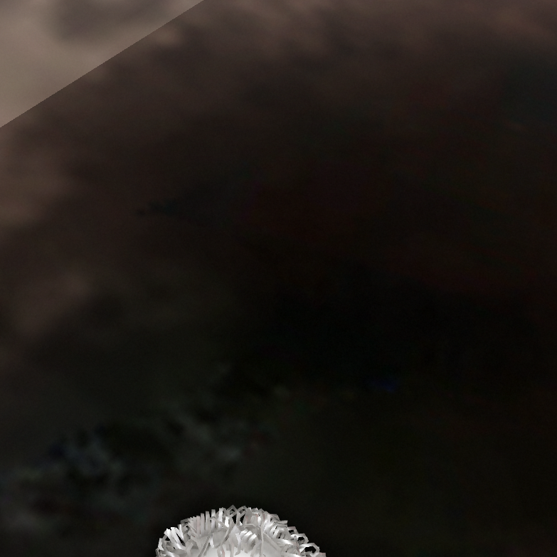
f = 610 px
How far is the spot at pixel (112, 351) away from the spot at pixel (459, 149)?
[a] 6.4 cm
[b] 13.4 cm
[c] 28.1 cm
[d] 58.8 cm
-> b
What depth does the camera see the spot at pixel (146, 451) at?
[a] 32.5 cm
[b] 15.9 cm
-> b
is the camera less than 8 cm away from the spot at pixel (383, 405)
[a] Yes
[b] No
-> b
